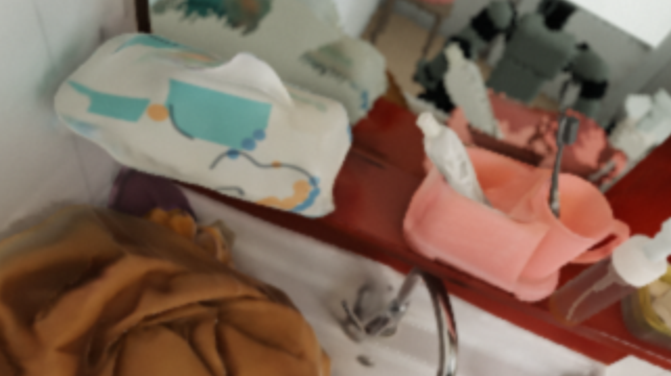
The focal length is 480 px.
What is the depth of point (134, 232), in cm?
58.4
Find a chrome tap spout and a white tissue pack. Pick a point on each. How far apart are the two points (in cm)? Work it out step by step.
Chrome tap spout: at (433, 283), depth ≈ 57.4 cm
White tissue pack: at (216, 141), depth ≈ 44.2 cm
Offset in the image plane ≈ 25.0 cm
Depth offset = 57.4 - 44.2 = 13.2 cm
Distance = √(offset in the image plane² + depth offset²) = √(25.0² + 13.2²) = 28.3 cm
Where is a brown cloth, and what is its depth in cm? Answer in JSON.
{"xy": [126, 368], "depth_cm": 47.2}
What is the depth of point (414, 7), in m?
0.424
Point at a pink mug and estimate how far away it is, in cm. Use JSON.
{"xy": [582, 224], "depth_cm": 52.6}
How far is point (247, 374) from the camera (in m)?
0.535
